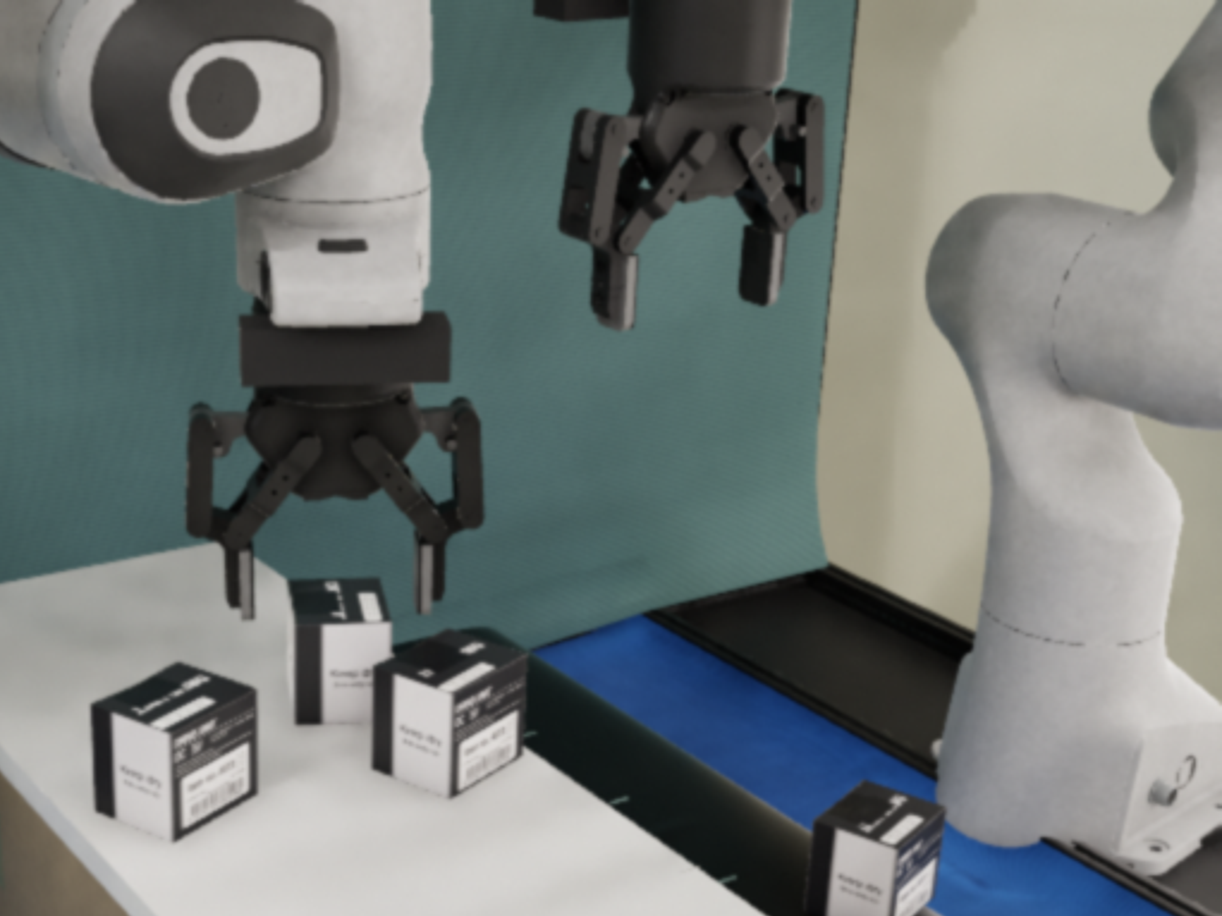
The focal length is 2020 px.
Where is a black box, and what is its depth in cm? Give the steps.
Location: (326, 639)
Endpoints: (339, 578), (339, 724)
Size in the image = 724 - 578 = 146 px
Actual size ~ 7.6 cm
Distance = focal length * actual size / size in the image = 2020 * 7.6 / 146 = 105.2 cm
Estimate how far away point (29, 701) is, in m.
1.00
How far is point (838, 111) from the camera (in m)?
1.53
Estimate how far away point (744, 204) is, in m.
1.01
